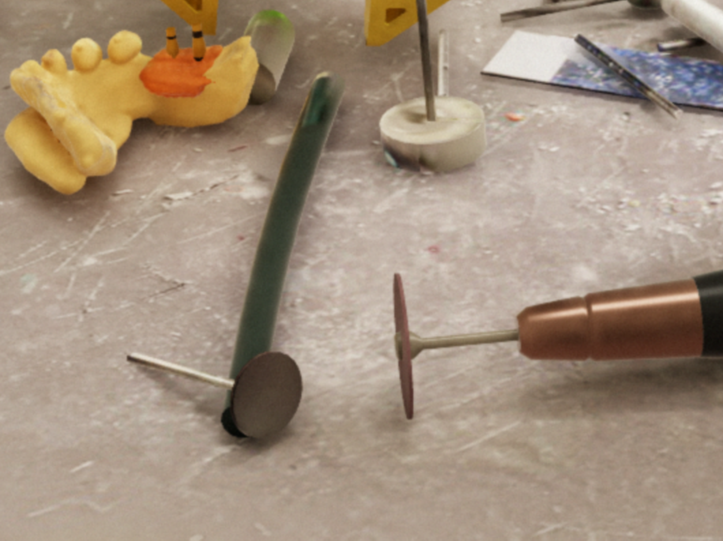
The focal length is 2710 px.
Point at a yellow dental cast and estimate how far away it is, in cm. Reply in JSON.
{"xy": [87, 115], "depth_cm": 59.9}
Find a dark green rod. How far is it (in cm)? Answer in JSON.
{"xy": [329, 94], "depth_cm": 61.2}
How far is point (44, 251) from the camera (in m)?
0.569
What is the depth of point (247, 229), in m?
0.575
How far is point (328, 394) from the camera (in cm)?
51.9
